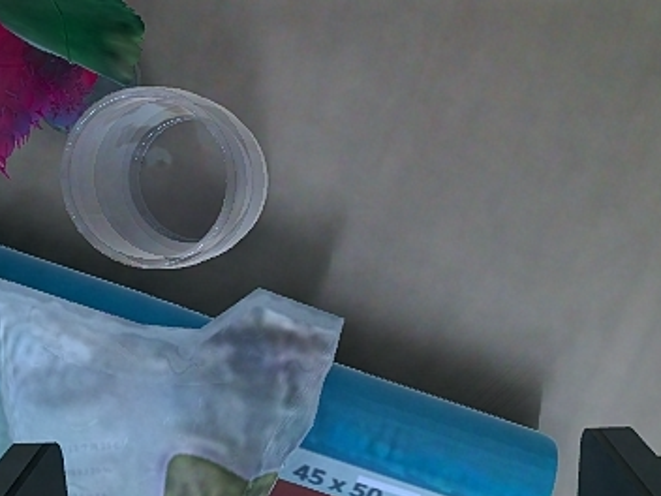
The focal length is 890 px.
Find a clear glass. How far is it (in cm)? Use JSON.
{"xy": [171, 213], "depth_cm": 30.2}
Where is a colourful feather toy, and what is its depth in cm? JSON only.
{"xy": [8, 66], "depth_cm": 25.5}
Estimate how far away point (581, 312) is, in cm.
30.9
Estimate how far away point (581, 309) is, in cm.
30.8
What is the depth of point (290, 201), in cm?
30.9
